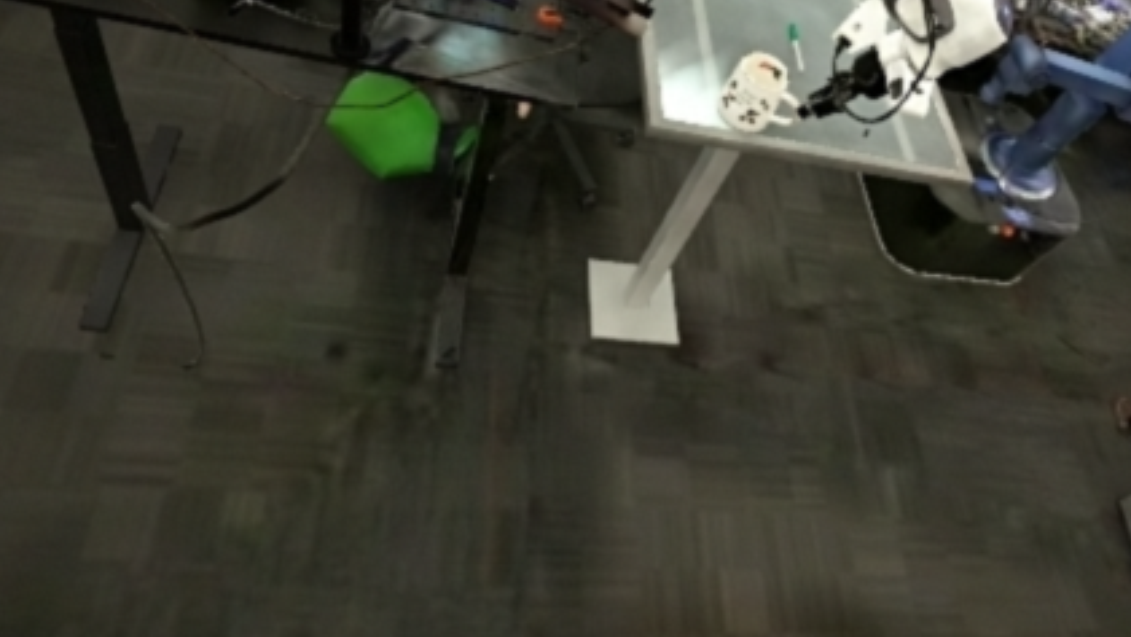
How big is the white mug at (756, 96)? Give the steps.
Actual size ≈ 12.9 cm
Endpoints: (748, 53), (762, 128)
Size in the image = sqrt((762 - 748)^2 + (128 - 53)^2) = 76 px
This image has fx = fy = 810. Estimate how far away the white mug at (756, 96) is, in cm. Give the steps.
Distance from the camera = focal length * actual size / size in the image = 810 * 12.9 / 76 = 137.5 cm
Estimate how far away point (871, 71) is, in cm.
122.5
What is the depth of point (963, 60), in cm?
114.2
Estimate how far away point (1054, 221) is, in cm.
275.3
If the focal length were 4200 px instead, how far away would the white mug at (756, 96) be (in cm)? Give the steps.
Distance from the camera = focal length * actual size / size in the image = 4200 * 12.9 / 76 = 712.9 cm
